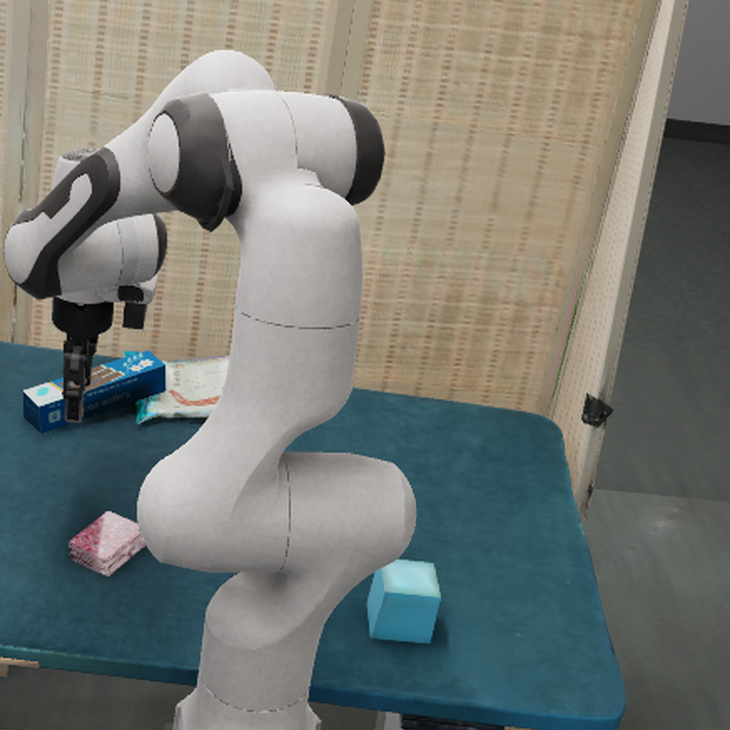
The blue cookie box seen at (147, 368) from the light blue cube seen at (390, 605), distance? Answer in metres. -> ~0.59 m
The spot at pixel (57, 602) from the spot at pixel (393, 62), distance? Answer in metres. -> ~1.03 m
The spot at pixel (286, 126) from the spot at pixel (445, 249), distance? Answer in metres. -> ~1.20 m
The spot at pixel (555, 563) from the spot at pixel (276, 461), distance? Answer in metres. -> ~0.77 m
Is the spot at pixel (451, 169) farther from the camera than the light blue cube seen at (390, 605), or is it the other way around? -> the spot at pixel (451, 169)
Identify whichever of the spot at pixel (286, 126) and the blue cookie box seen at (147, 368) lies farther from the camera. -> the blue cookie box seen at (147, 368)
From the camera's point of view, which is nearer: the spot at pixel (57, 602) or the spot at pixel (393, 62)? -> the spot at pixel (57, 602)
